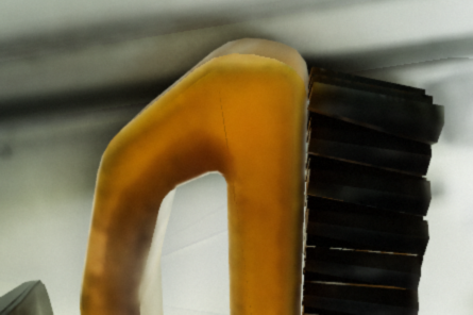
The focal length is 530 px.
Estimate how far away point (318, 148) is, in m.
0.09
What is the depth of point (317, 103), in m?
0.08
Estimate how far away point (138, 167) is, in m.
0.09
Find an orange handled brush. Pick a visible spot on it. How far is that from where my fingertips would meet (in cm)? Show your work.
Where the fingertips would meet: at (265, 310), depth ≈ 10.0 cm
Orange handled brush: at (256, 118), depth ≈ 8.1 cm
Ahead = object depth − fingertip depth = 8.1 − 10.0 = -1.9 cm
Right of the fingertips ≈ -0.1 cm
Down from the fingertips ≈ -3.5 cm
Straight-line distance = √(ahead² + right² + down²) = √((-1.9)² + (-0.1)² + (-3.5)²) = 4.0 cm
